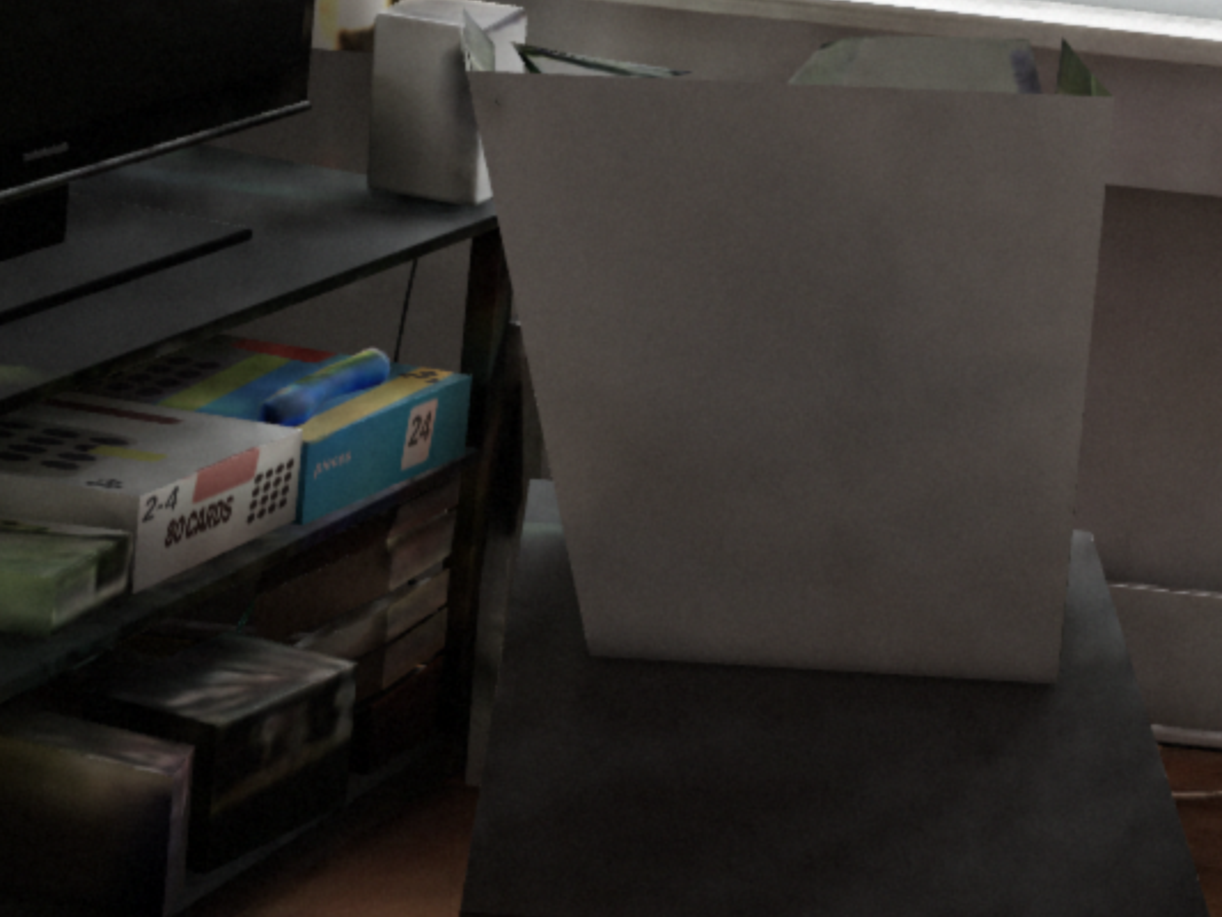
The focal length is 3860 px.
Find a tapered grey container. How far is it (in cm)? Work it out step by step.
Position in the image: (915, 223)
Edge pixels: (759, 666), (786, 82)
Size in pixels = sqrt((786 - 759)**2 + (666 - 82)**2) = 585 px
Physical size ~ 43.0 cm
Depth = focal length * physical size / size in pixels = 3860 * 43.0 / 585 = 283.7 cm
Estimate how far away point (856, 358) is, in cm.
280.6
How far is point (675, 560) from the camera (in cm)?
279.7
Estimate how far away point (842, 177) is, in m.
2.788
